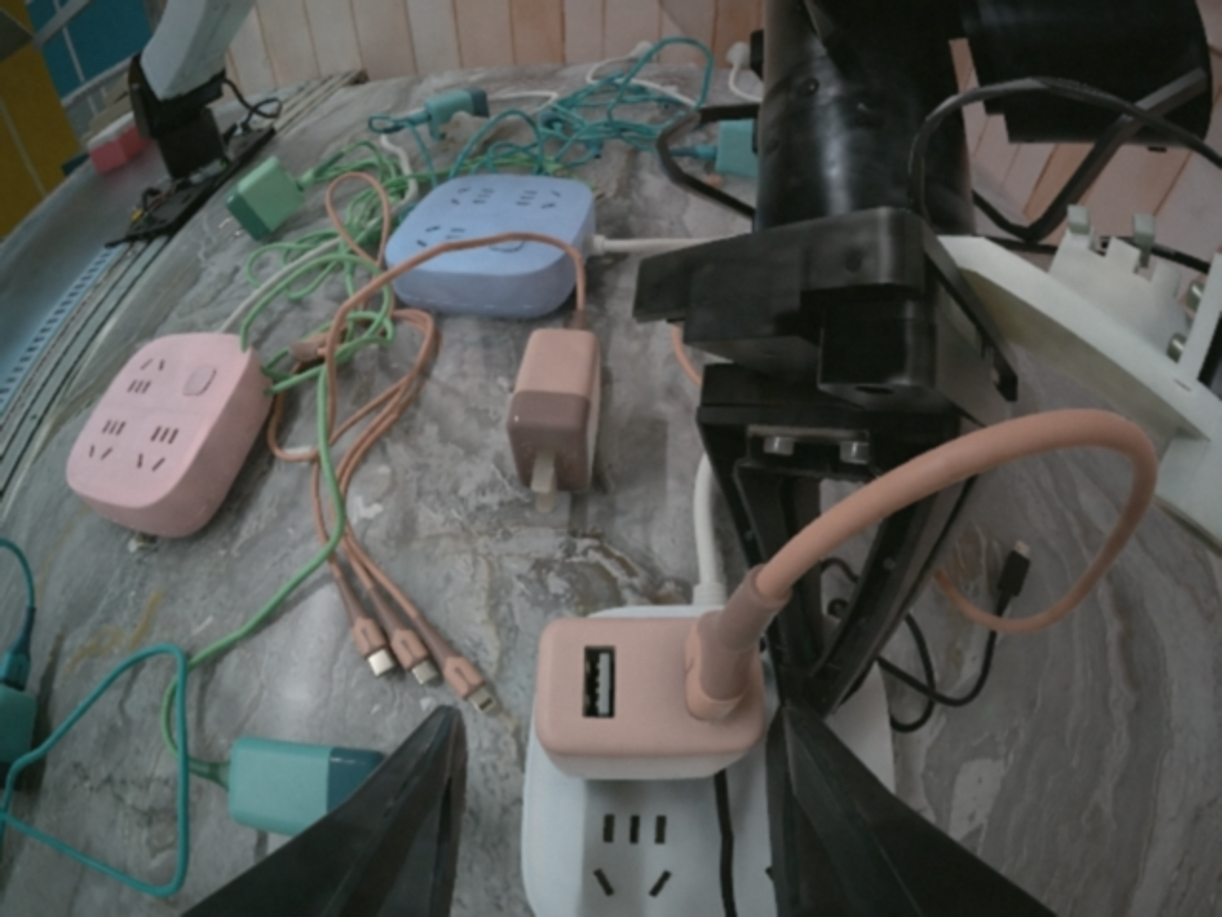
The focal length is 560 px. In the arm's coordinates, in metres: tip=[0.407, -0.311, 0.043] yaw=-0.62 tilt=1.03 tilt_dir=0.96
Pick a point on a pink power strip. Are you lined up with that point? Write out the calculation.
Pink power strip: pixel (180, 417)
Where the gripper would land, going straight down: (611, 749)
Error right in the image ≈ -0.184 m
Error up in the image ≈ 0.110 m
Image right, in the arm's axes = (cos(yaw), sin(yaw)) = (cos(-0.62), sin(-0.62)) = (0.814, -0.581)
Image up, in the arm's axes = (-sin(yaw), cos(yaw)) = (0.581, 0.814)
Move = error right × image right + error up × image up = -0.184 × (0.814, -0.581) + 0.110 × (0.581, 0.814) = (-0.086, 0.196) m
Target = tip + move = (0.407, -0.311) + (-0.086, 0.196) = (0.321, -0.115) m
Length of the move = √((-0.086)² + 0.196²) = 0.214 m
Lined up (within 0.02 m)? 0.214 ≥ 0.02, so no
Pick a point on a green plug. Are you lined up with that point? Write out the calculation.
Green plug: pixel (273, 184)
Where the gripper would land, going straight down: (611, 749)
Error right in the image ≈ -0.223 m
Error up in the image ≈ 0.304 m
Image right, in the arm's axes = (cos(yaw), sin(yaw)) = (cos(-0.62), sin(-0.62)) = (0.814, -0.581)
Image up, in the arm's axes = (-sin(yaw), cos(yaw)) = (0.581, 0.814)
Move = error right × image right + error up × image up = -0.223 × (0.814, -0.581) + 0.304 × (0.581, 0.814) = (-0.005, 0.377) m
Target = tip + move = (0.407, -0.311) + (-0.005, 0.377) = (0.402, 0.066) m
Length of the move = √((-0.005)² + 0.377²) = 0.377 m
Lined up (within 0.02 m)? 0.377 ≥ 0.02, so no
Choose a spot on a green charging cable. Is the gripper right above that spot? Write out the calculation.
Green charging cable: pixel (333, 476)
Where the gripper would land, going straight down: (611, 749)
Error right in the image ≈ -0.093 m
Error up in the image ≈ 0.080 m
Image right, in the arm's axes = (cos(yaw), sin(yaw)) = (cos(-0.62), sin(-0.62)) = (0.814, -0.581)
Image up, in the arm's axes = (-sin(yaw), cos(yaw)) = (0.581, 0.814)
Move = error right × image right + error up × image up = -0.093 × (0.814, -0.581) + 0.080 × (0.581, 0.814) = (-0.029, 0.119) m
Target = tip + move = (0.407, -0.311) + (-0.029, 0.119) = (0.378, -0.192) m
Length of the move = √((-0.029)² + 0.119²) = 0.122 m
Lined up (within 0.02 m)? 0.122 ≥ 0.02, so no
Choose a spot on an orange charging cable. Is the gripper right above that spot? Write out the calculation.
Orange charging cable: pixel (428, 329)
Where the gripper would land, going straight down: (611, 749)
Error right in the image ≈ -0.086 m
Error up in the image ≈ 0.178 m
Image right, in the arm's axes = (cos(yaw), sin(yaw)) = (cos(-0.62), sin(-0.62)) = (0.814, -0.581)
Image up, in the arm's axes = (-sin(yaw), cos(yaw)) = (0.581, 0.814)
Move = error right × image right + error up × image up = -0.086 × (0.814, -0.581) + 0.178 × (0.581, 0.814) = (0.033, 0.195) m
Target = tip + move = (0.407, -0.311) + (0.033, 0.195) = (0.440, -0.116) m
Length of the move = √(0.033² + 0.195²) = 0.198 m
Lined up (within 0.02 m)? 0.198 ≥ 0.02, so no
